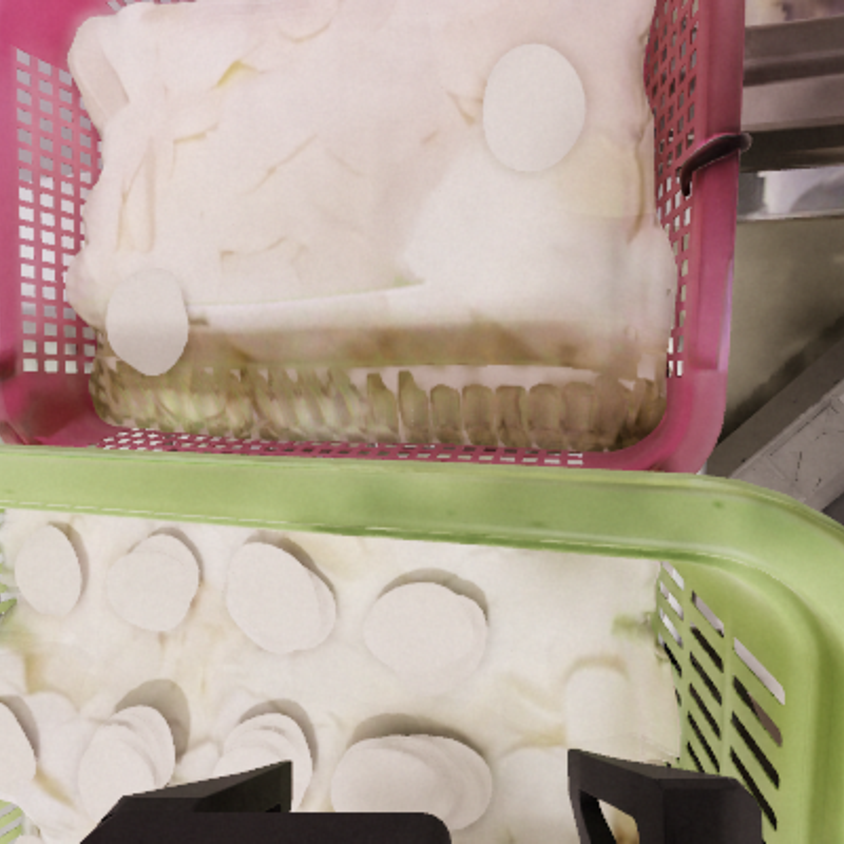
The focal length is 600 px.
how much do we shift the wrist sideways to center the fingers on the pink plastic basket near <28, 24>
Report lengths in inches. left: 9.2 inches
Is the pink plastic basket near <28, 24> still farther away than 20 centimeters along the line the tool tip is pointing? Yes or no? no
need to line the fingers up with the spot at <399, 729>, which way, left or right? left
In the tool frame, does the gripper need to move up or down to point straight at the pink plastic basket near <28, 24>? up
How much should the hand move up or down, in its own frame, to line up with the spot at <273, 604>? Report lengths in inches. up: 0.5 inches
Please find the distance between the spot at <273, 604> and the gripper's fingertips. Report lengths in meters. 0.195 meters
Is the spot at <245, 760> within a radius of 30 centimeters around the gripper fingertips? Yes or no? yes
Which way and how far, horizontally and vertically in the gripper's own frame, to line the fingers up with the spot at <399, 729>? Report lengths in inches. left: 0.7 inches and down: 2.3 inches
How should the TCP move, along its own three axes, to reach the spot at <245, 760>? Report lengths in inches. left: 4.4 inches, down: 3.2 inches and forward: 6.7 inches
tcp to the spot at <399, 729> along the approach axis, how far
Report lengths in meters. 0.162 meters
